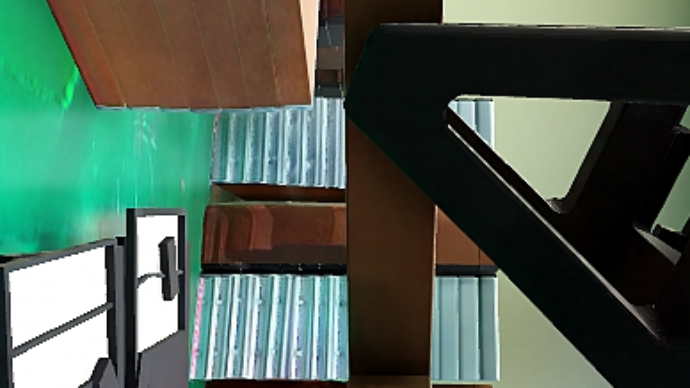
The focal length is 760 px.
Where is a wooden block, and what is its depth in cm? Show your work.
Position in the image: (402, 328)
Edges: (348, 339), (432, 339)
Span in pixels = 432 − 348 = 84 px
True span ≈ 1.5 cm
Depth = focal length × true span ÷ span in pixels = 760 × 1.5 ÷ 84 = 13.6 cm
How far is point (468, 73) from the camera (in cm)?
11.1
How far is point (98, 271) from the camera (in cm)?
33.0
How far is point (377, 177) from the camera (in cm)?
12.4
